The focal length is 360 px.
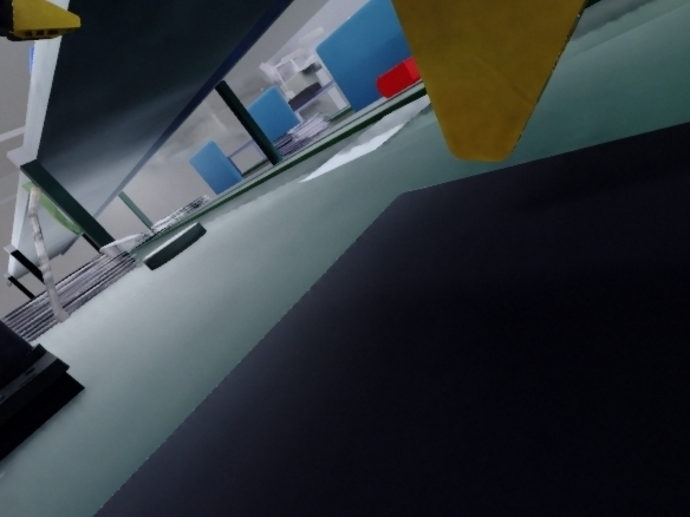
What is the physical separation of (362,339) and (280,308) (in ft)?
0.358

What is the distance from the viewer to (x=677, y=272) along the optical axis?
0.047 meters

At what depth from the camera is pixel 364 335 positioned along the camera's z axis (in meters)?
0.089

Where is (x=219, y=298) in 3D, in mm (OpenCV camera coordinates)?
(-79, 21, 283)

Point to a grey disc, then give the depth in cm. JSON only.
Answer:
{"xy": [197, 230], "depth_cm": 72.5}

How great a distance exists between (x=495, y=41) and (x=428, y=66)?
0.055 feet

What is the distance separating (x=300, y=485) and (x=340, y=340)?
0.032 metres

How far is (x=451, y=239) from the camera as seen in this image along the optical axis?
3.81 inches

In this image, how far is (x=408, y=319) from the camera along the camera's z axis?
83 mm

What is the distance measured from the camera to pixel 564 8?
0.058m

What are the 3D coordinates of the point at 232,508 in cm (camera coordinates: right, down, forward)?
(-1.7, 4.1, 7.6)

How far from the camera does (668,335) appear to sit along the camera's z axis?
4.3 cm

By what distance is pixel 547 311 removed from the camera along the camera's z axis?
58 millimetres

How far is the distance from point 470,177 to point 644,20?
0.847ft

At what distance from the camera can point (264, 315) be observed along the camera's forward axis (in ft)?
0.655
